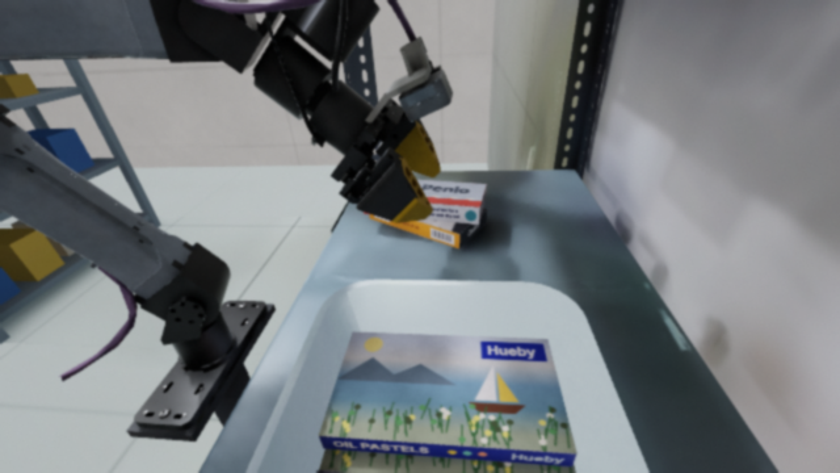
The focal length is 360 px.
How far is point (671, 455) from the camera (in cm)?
24.0
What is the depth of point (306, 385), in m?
0.239
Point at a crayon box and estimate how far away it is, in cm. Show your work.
Position in the image: (421, 411)
Opposite edges: (334, 386), (564, 403)
Size in the image = √((564 − 334)² + (403 − 386)²) = 231 px
Real size ≈ 15.5 cm
Depth = focal length × real size ÷ size in the image = 360 × 15.5 ÷ 231 = 24.2 cm
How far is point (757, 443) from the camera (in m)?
0.243
